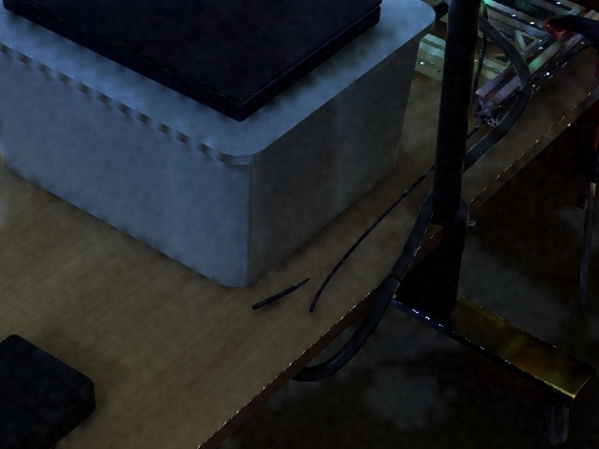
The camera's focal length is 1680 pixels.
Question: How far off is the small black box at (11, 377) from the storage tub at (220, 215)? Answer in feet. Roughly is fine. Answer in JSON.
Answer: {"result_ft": 1}

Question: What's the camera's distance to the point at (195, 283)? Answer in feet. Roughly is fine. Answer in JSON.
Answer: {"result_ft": 6}

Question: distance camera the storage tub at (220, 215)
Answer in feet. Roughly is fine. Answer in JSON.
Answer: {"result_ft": 6}

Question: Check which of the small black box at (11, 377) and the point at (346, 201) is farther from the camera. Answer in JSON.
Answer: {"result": "point at (346, 201)"}

